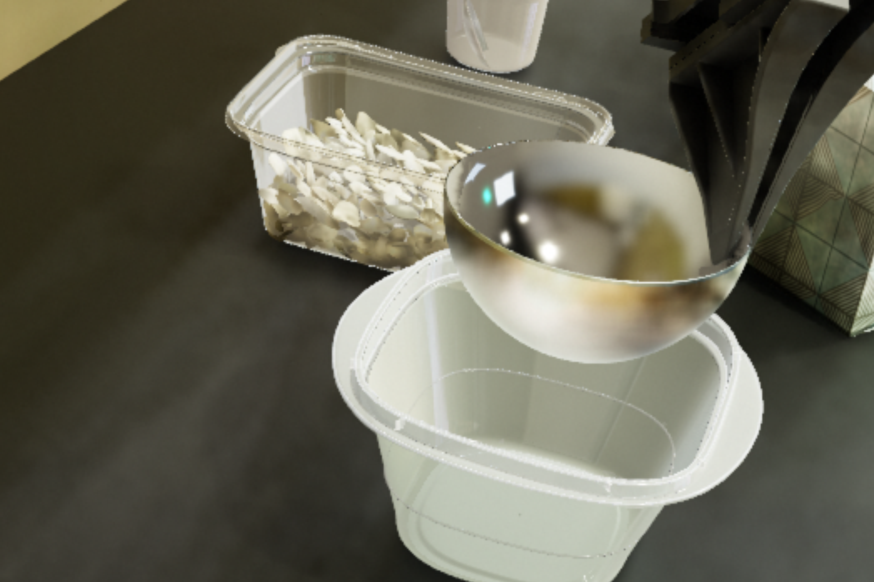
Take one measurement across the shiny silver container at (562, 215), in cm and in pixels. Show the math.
Physical span ≈ 11.3 cm
Opposite edges: (443, 224), (735, 282)
Span in pixels = √((735 - 443)² + (282 - 224)²) = 298 px
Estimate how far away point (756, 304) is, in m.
0.989
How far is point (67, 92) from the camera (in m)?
1.070
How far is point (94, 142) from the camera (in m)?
1.027
